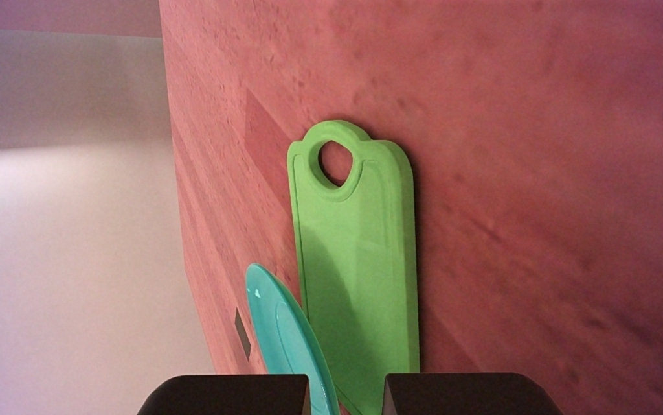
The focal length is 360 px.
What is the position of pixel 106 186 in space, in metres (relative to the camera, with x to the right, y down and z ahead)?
(-0.739, -0.069, 1.176)

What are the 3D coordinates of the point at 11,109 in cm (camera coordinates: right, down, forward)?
(-127.2, -38.8, 142.4)

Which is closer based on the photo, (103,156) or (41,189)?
(41,189)

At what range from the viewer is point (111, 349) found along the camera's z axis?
30.39 inches

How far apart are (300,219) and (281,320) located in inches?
2.10

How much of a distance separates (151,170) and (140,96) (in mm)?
640

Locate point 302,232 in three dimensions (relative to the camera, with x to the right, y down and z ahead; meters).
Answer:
(-0.015, 0.013, 0.187)

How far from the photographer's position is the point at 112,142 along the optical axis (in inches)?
54.09

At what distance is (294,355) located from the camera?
0.601 feet

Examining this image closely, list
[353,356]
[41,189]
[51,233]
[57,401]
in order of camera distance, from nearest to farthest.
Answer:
[353,356]
[57,401]
[51,233]
[41,189]

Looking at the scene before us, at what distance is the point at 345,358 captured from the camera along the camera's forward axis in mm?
171

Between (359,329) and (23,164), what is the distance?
147.2 centimetres

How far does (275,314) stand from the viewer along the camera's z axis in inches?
7.59

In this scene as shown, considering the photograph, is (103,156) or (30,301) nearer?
(30,301)

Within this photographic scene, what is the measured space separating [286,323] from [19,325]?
2.974ft

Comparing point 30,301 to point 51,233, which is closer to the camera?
point 30,301

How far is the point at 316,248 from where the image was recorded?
17.6 cm

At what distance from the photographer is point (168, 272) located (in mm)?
955

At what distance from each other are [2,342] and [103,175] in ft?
2.028

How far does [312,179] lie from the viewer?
164 millimetres

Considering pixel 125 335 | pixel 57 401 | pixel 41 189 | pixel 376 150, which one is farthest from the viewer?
pixel 41 189

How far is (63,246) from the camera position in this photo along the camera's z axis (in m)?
0.958

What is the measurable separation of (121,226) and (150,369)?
18.63 inches
